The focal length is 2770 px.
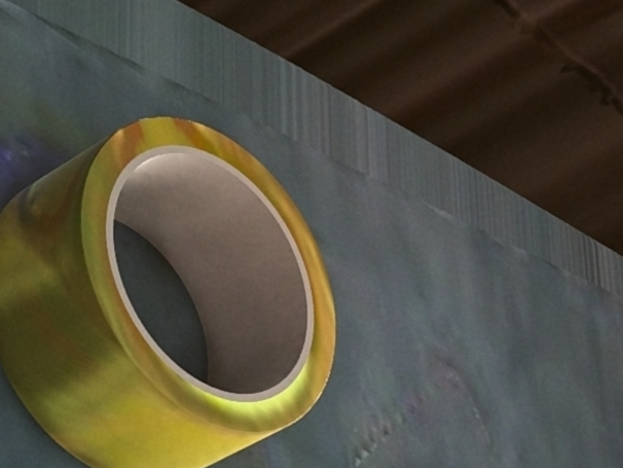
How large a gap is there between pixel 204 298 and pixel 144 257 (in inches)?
1.07

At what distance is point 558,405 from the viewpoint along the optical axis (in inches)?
45.93

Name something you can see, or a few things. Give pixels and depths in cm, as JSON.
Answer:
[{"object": "yellow tape roll", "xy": [125, 378], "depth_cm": 92.3}]

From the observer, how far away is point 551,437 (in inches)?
45.45

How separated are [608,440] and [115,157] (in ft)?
1.059

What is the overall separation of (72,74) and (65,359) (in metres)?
0.144

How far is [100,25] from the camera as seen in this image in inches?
41.58

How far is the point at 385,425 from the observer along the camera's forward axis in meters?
1.082

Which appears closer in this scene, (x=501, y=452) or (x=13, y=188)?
(x=13, y=188)

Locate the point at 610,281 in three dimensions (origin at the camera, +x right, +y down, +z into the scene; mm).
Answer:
(133, 21, 1229)

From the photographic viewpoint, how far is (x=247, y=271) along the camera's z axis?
1012mm

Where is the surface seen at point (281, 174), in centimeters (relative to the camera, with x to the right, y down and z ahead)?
(-1.2, -2.4, 109.7)

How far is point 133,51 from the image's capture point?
106.3 centimetres

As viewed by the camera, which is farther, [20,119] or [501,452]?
[501,452]

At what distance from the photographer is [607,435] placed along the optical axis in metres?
1.183

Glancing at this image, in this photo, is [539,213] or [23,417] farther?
[539,213]

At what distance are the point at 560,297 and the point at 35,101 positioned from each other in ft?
0.947

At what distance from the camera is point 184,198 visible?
1.005m
